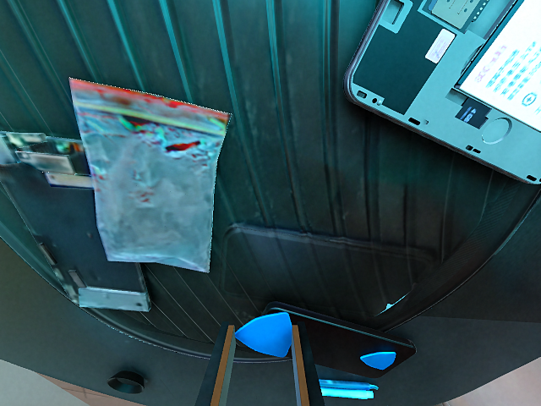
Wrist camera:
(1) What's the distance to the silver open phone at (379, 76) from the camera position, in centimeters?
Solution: 7.8 centimeters from the camera.
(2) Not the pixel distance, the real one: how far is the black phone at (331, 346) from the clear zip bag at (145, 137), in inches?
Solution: Around 8.3 inches, point to point.
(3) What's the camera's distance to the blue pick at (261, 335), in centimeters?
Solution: Approximately 10.6 centimeters.
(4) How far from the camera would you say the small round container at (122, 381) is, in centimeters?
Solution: Maybe 24.4 centimeters.
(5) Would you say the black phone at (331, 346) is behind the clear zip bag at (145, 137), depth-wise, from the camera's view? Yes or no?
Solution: Yes
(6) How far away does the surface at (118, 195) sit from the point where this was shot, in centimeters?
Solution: Close to 11.1 centimeters.
